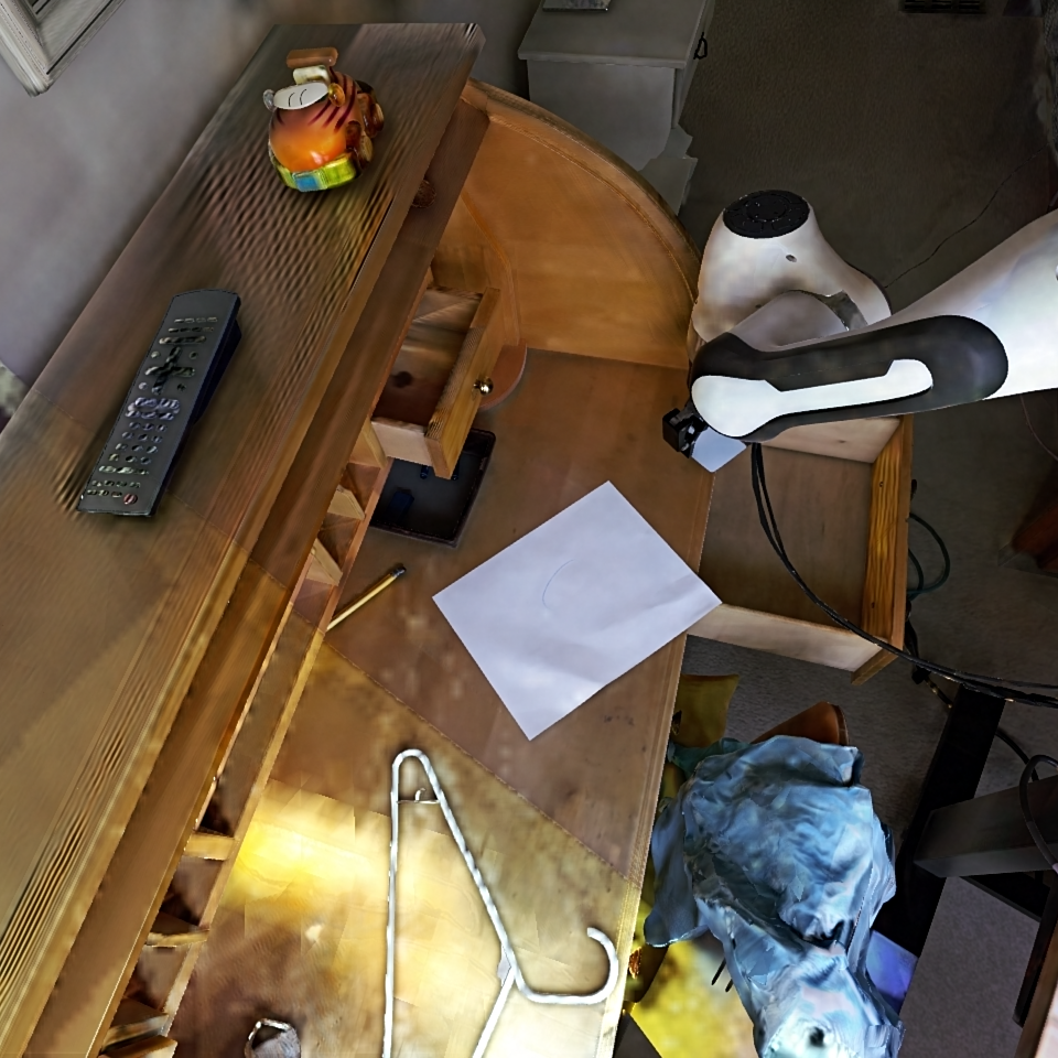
(1) Does the dark grey remote control measure less than 3.4 centimetres from side to side?
Solution: No.
(2) Next: overall length of the dark grey remote control. I need it in cm.
Solution: 19.2 centimetres.
(3) Now find how far the white clothes hanger at (509, 969) is from the orange toy car at (331, 120). I need it in cm.
Solution: 80.1 centimetres.
(4) Of the white clothes hanger and the orange toy car at (331, 120), which lies nearer to the camera?
Solution: The orange toy car.
(5) Depth reading at the dark grey remote control in cm?
Solution: 51.7 centimetres.
